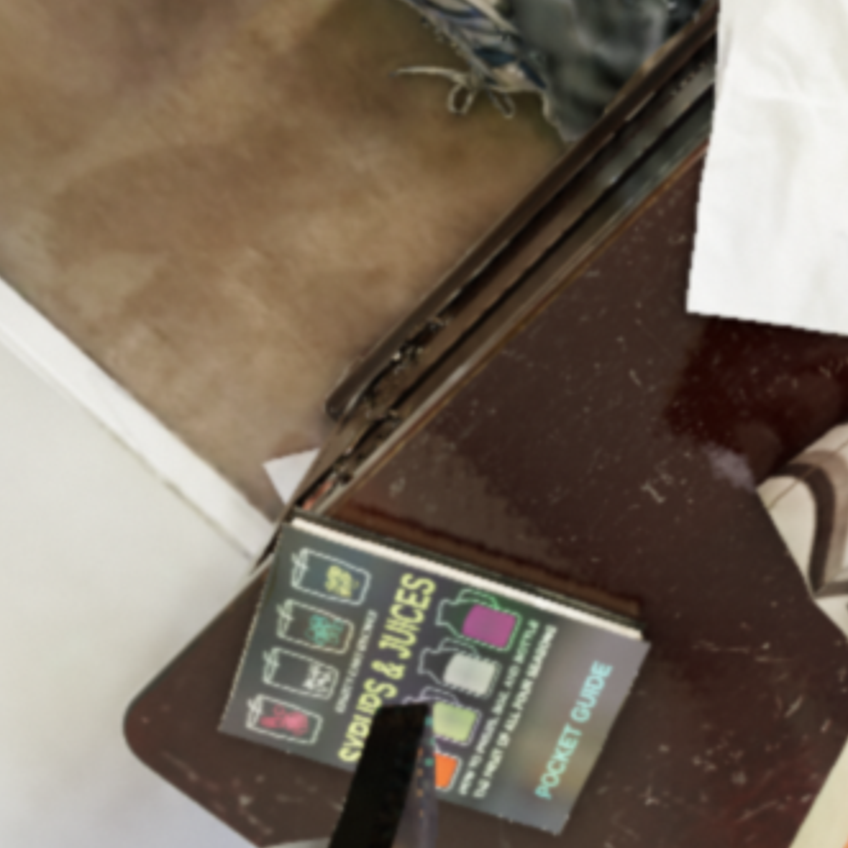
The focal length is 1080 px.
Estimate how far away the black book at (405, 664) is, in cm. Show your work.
Actual span: about 21.6 cm
Edge pixels: (253, 617), (609, 728)
Span in the image = sqrt((609 - 253)^2 + (728 - 617)^2) = 373 px
Depth = focal length * actual span / span in the image = 1080 * 21.6 / 373 = 62.5 cm
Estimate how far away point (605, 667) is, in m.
0.626
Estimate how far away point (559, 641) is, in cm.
61.9
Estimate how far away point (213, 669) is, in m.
0.655
